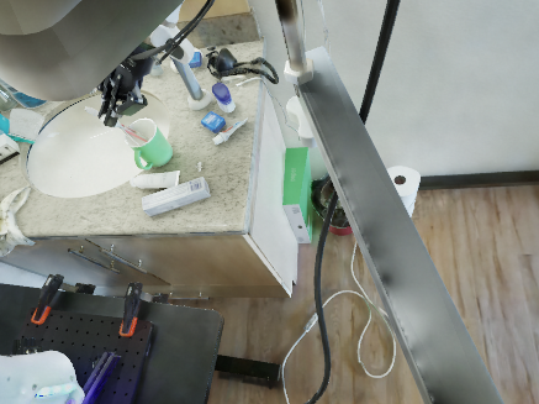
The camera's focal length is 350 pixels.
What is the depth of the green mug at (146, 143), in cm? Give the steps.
Actual span: about 7.1 cm
Endpoints: (134, 150), (163, 135)
Span in the image = sqrt((163 - 134)^2 + (150 - 135)^2) = 33 px
Distance = focal length * actual span / span in the image = 350 * 7.1 / 33 = 75.3 cm
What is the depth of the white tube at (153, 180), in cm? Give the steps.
Actual span: about 9.6 cm
Endpoints: (135, 183), (178, 178)
Span in the image = sqrt((178 - 135)^2 + (183 - 178)^2) = 43 px
Distance = focal length * actual span / span in the image = 350 * 9.6 / 43 = 78.1 cm
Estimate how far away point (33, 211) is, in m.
0.84
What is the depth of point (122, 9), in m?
0.06
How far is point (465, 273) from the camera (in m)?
1.44
